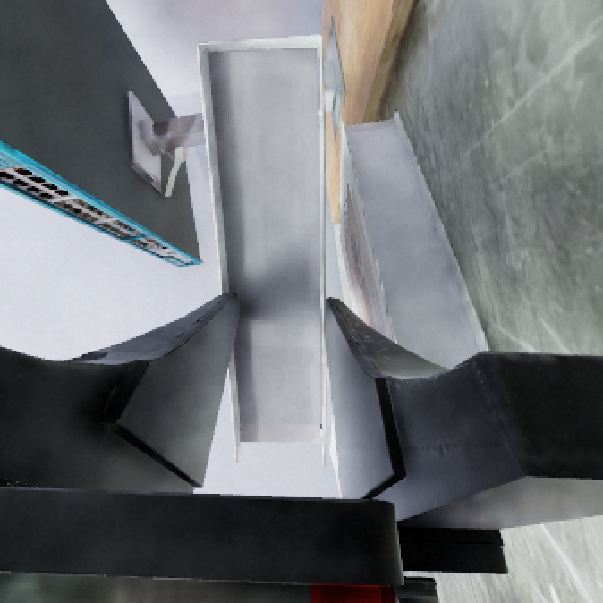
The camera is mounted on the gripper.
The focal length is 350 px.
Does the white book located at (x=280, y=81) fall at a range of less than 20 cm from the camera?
Yes.
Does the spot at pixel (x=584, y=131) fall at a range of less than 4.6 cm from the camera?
No.
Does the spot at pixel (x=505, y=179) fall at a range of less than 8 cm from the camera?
No.
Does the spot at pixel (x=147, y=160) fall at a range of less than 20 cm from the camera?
No.
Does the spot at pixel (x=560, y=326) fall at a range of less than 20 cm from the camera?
Yes.
